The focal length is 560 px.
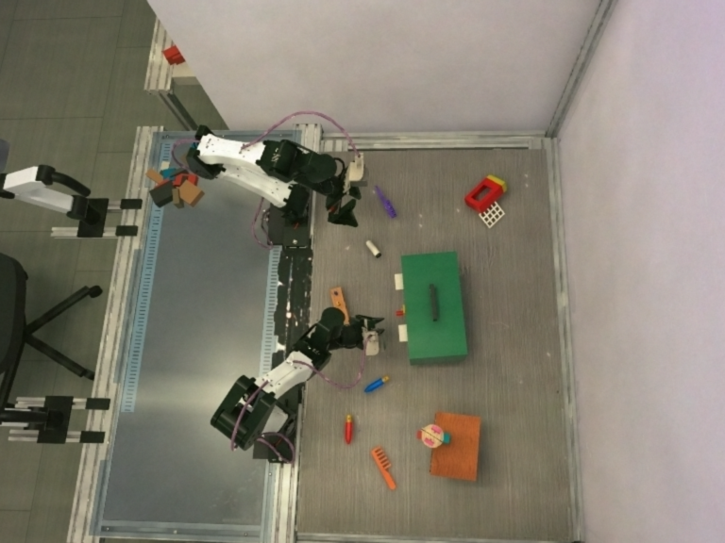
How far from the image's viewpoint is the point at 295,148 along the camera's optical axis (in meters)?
1.340

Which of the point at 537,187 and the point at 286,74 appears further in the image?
the point at 537,187

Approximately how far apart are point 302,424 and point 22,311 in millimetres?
1219

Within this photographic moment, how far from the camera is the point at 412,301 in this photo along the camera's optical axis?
1.477 metres

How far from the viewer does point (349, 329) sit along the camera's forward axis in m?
1.416

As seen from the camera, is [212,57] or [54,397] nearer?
[212,57]

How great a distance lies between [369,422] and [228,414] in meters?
0.486

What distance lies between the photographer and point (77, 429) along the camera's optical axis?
7.837 feet

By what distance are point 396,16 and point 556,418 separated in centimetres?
109.8

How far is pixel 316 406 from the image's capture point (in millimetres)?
1556

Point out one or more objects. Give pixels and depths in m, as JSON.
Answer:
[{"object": "toolbox", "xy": [441, 344], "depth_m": 1.435}, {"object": "red rectangular block", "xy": [495, 185], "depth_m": 1.634}]

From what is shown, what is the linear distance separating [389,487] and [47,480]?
5.342ft

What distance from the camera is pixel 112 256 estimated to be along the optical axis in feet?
8.532

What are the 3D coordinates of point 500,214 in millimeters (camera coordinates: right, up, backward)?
(414, 170, -1659)

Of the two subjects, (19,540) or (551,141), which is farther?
(19,540)

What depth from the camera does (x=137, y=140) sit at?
186.4 centimetres

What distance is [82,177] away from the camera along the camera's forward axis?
273.8cm

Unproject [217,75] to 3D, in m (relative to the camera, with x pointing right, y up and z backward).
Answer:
(-0.405, 0.550, -1.594)
